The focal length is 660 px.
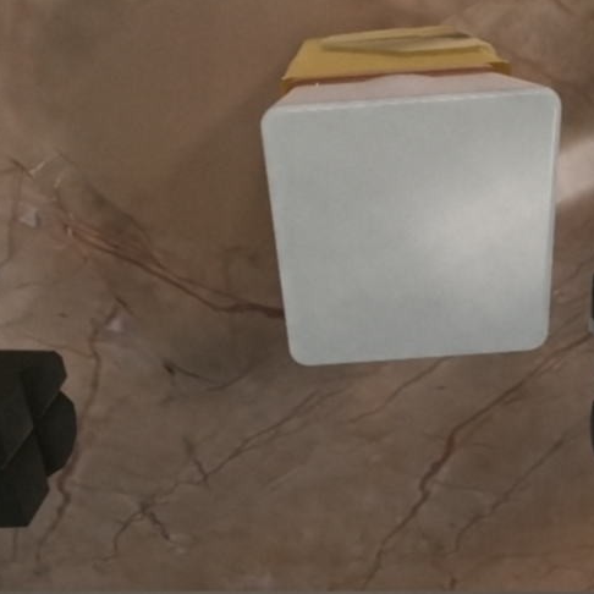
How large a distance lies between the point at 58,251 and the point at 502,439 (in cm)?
22.5

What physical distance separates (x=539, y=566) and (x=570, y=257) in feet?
0.61

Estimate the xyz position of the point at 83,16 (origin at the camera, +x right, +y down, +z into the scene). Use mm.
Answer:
(-78, -103, 249)

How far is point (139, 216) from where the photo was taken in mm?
282

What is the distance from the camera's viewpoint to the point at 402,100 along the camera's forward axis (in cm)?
11.5

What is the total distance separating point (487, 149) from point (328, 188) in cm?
3.0

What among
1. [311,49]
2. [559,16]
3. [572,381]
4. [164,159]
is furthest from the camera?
[572,381]

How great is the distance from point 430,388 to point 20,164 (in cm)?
20.3

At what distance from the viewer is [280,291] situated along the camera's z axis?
294 mm

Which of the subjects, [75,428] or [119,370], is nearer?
[75,428]

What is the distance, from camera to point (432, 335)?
13.5 centimetres

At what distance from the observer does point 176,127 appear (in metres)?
0.27

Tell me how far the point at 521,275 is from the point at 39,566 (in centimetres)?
34.2

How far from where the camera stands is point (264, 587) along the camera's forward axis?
37.5cm

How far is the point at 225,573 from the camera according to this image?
0.37m

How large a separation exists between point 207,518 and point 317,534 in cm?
5.9

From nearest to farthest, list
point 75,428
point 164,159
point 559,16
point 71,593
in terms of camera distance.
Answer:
point 71,593
point 75,428
point 559,16
point 164,159

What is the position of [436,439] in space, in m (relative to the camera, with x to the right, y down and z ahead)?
(0.070, 0.071, 0.324)

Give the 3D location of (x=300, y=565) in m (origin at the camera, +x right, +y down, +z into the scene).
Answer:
(0.002, 0.147, 0.367)

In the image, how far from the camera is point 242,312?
11.78 inches

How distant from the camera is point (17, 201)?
0.28 metres

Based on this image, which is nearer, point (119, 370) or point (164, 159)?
point (164, 159)

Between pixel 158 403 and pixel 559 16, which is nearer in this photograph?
pixel 559 16
